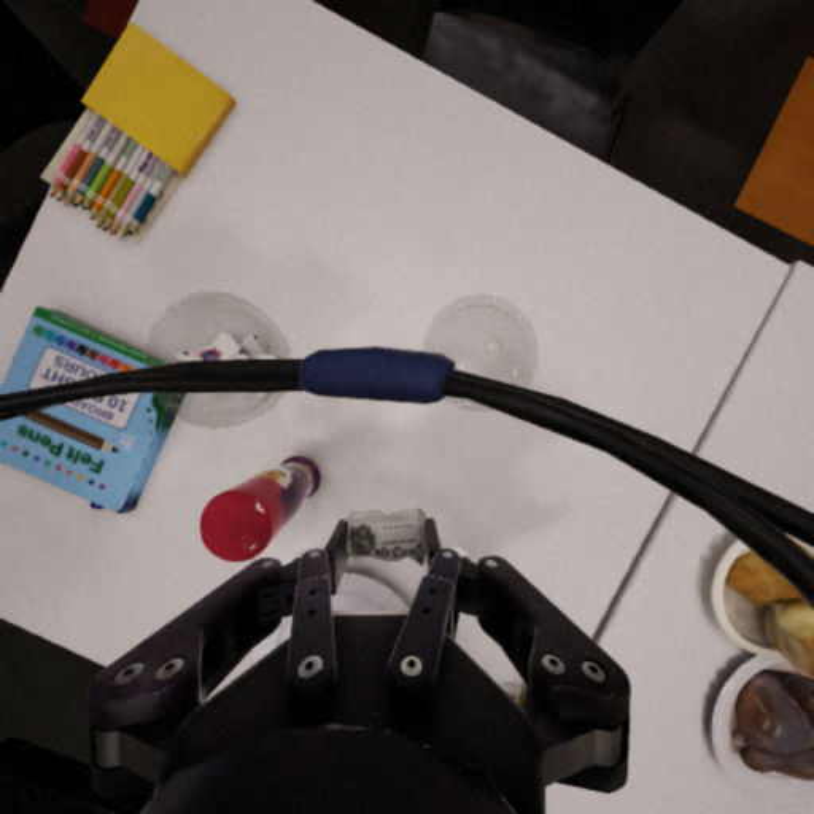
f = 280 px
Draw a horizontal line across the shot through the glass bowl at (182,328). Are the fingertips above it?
no

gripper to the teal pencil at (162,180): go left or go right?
left

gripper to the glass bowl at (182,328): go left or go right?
left

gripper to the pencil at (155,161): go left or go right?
left

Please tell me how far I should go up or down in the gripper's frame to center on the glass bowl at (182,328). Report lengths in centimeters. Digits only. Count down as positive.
-14.9

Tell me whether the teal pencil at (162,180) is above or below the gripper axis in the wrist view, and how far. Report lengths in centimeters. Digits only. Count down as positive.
-30.9

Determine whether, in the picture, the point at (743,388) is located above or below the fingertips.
above

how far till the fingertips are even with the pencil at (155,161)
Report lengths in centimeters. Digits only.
13.0

